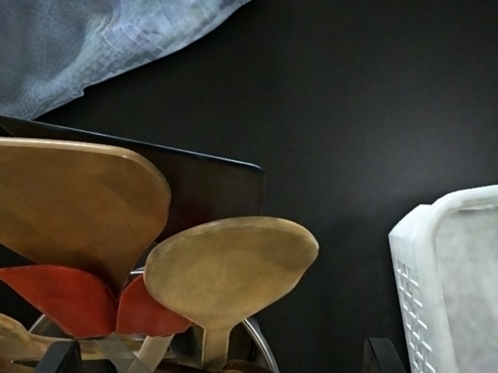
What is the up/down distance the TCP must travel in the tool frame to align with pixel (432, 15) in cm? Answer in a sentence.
Go 10.9 cm up.
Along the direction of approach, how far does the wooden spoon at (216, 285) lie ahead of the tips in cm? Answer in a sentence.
It's 4.3 cm.
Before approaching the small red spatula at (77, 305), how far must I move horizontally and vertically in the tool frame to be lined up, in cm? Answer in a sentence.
The sideways and vertical offset from the gripper's axis to the small red spatula at (77, 305) is 6.8 cm to the left and 2.4 cm down.
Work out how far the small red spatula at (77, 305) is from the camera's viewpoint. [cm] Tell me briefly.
20.2 cm from the camera.
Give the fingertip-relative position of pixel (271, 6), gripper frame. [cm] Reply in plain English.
2.7 cm to the right, 11.6 cm up and 32.7 cm forward to reach pixel (271, 6).
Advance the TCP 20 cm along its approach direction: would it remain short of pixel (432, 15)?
Yes.
